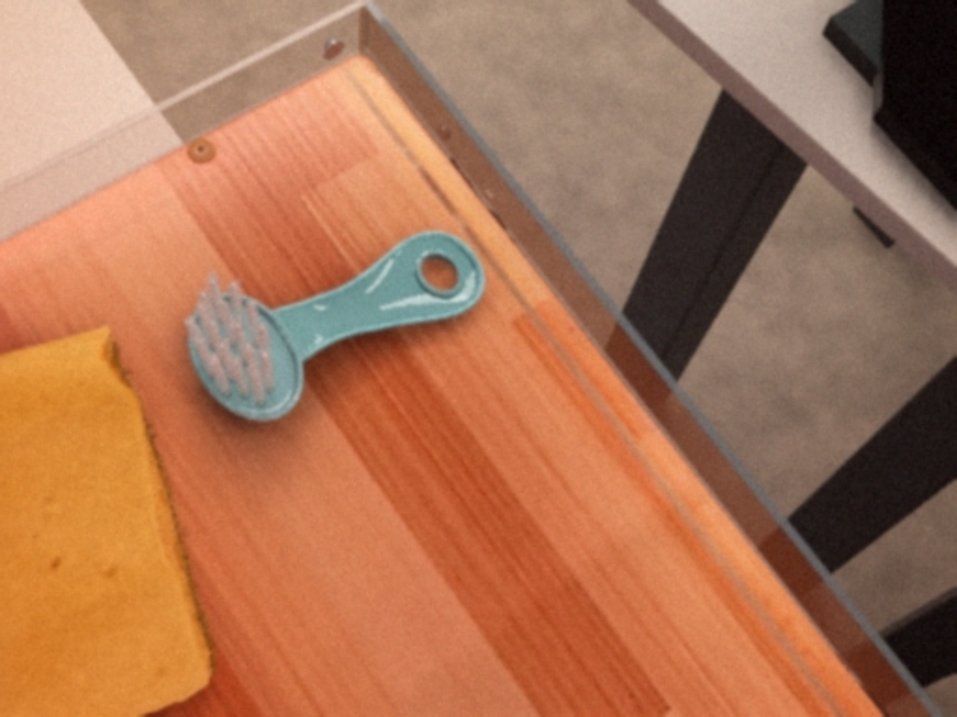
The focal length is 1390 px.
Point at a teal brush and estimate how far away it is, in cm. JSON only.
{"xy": [245, 376], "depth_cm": 39.9}
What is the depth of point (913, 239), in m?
0.450
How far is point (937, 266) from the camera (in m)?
0.449
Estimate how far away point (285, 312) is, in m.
0.407
